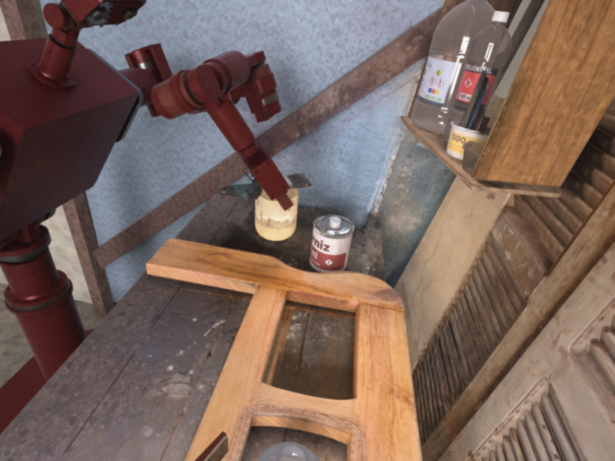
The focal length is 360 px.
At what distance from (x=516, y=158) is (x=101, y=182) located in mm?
1443

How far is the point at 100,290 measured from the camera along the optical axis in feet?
5.556

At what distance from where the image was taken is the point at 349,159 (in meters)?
1.251

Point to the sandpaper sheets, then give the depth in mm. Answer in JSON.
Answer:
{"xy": [467, 116], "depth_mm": 764}

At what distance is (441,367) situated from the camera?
1079 mm

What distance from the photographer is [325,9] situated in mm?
1024

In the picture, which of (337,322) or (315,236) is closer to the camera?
(337,322)

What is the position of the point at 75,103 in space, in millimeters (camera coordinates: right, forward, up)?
(-395, 618, 217)

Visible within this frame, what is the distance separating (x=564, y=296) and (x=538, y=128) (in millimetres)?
295

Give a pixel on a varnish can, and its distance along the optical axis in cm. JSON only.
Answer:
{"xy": [328, 248], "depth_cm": 94.5}

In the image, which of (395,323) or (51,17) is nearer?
(51,17)

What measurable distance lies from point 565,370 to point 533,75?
0.474 metres

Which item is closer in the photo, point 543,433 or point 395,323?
point 543,433

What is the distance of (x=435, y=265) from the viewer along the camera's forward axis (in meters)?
1.183

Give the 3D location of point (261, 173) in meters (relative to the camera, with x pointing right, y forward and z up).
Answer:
(-0.081, 0.640, 0.101)

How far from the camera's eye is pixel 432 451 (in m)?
0.965

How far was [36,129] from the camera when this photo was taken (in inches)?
21.53

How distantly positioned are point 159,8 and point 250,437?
3.857 ft

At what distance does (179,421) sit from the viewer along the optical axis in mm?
620
